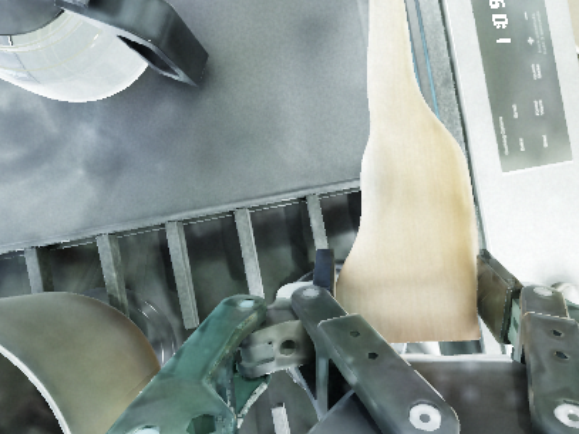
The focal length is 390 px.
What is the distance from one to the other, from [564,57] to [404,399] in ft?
1.33

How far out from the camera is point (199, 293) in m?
0.39

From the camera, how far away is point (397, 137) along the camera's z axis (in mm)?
160

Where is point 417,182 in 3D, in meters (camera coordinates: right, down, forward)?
(0.053, -0.014, 0.155)

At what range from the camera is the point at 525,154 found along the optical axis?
0.33 meters

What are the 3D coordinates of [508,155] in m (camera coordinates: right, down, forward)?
(0.194, -0.054, 0.328)

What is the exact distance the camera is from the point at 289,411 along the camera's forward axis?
37.8cm

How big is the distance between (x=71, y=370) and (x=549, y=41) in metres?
0.45

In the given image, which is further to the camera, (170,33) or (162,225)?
(162,225)

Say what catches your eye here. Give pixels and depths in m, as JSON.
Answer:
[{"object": "stove grate", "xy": [39, 268], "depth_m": 0.348}, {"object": "wooden utensil", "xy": [413, 266], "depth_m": 0.147}]

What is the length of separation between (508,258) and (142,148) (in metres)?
0.33

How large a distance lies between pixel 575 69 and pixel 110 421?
464 mm

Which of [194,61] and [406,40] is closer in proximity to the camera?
[406,40]

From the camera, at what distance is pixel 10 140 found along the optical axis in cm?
35.4

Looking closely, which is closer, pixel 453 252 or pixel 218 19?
pixel 453 252

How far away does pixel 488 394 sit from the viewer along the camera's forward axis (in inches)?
3.09

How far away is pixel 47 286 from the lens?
35.2 cm

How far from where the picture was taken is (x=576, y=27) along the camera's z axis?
1.16 m
